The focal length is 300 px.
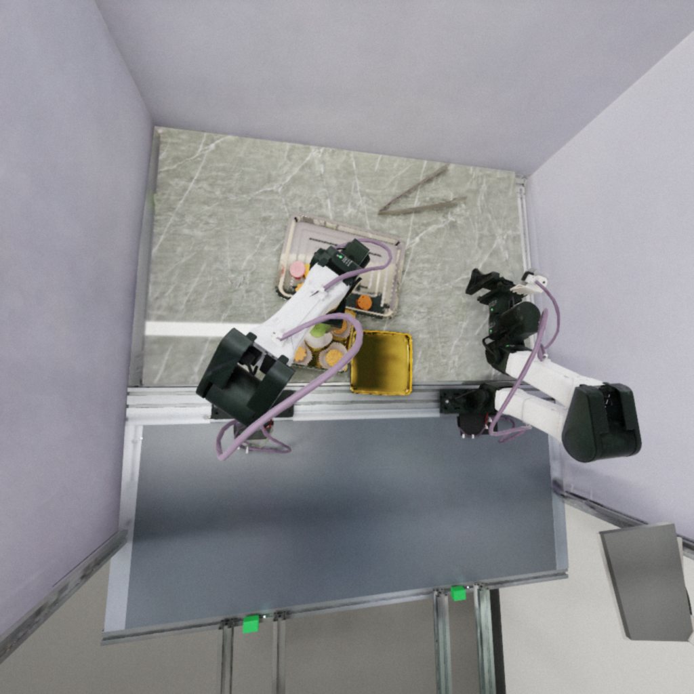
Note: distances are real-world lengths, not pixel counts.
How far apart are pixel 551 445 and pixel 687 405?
1.137ft

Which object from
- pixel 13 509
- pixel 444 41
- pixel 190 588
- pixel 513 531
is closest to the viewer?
pixel 13 509

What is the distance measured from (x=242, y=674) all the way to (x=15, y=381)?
5.545 feet

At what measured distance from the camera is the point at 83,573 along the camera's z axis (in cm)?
54.6

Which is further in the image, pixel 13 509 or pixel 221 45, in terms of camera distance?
pixel 221 45

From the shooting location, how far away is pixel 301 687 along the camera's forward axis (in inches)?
54.49

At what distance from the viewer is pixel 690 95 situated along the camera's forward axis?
2.068 feet

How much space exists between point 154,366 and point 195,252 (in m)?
0.314

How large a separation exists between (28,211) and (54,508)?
47.0 centimetres

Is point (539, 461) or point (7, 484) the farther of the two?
point (539, 461)

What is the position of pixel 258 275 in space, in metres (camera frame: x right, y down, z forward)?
(-0.242, -0.195, 0.824)

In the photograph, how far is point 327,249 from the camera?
485 mm

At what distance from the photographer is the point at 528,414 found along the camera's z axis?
644mm

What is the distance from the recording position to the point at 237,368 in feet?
1.324

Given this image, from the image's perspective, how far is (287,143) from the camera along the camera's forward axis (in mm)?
888

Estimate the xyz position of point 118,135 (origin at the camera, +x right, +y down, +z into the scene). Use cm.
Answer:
(-50.1, -46.2, 66.1)

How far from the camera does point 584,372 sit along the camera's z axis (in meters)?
0.867

